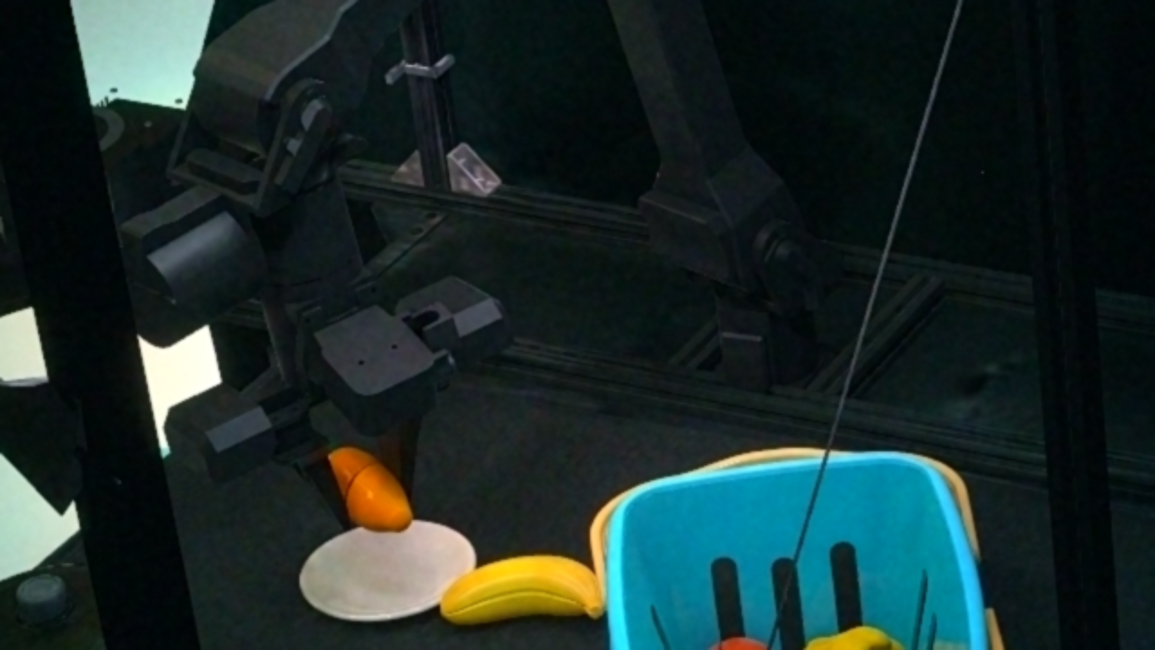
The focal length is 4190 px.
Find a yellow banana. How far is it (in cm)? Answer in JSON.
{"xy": [480, 585], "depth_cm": 229.2}
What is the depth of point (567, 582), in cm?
228.6
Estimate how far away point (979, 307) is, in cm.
254.0
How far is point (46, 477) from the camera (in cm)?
118.6
